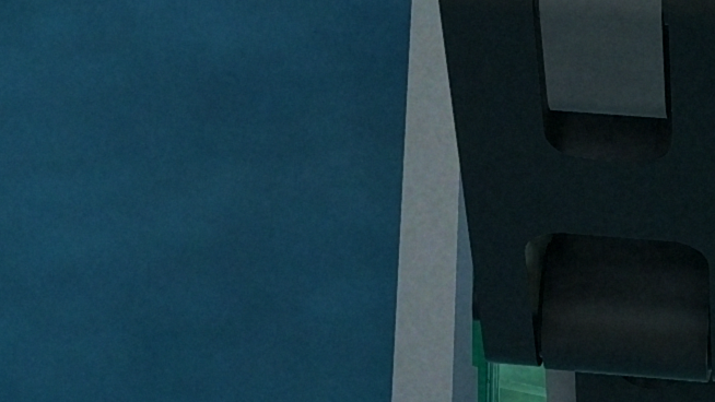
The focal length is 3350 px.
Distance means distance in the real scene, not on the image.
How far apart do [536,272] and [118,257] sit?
0.222 meters

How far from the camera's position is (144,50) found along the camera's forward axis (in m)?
0.532

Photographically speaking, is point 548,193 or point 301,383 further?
point 301,383

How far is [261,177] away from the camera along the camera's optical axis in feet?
1.668

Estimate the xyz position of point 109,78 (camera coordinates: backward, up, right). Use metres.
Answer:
(-0.527, 0.019, -0.039)

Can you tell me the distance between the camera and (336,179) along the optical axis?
50.7 centimetres

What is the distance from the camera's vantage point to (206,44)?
0.532 meters

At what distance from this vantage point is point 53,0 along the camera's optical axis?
0.542 m

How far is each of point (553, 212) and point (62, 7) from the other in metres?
0.283

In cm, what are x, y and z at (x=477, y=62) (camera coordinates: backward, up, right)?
(-25.3, 1.0, 0.9)

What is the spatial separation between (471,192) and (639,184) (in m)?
0.014

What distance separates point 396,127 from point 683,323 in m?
0.235

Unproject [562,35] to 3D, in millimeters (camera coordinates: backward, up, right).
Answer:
(-248, 12, 15)

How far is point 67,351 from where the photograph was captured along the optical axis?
19.07 inches

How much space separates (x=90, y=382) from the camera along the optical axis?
47.9 centimetres

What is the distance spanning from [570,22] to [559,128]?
0.016m

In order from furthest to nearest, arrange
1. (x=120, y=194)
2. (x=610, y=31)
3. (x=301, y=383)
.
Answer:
(x=120, y=194) > (x=301, y=383) > (x=610, y=31)

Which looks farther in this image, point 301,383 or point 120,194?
point 120,194

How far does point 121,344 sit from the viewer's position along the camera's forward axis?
48.5 cm

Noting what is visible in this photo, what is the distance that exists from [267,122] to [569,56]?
0.882ft

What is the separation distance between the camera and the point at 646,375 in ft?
0.939

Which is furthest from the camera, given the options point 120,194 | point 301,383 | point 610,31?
point 120,194
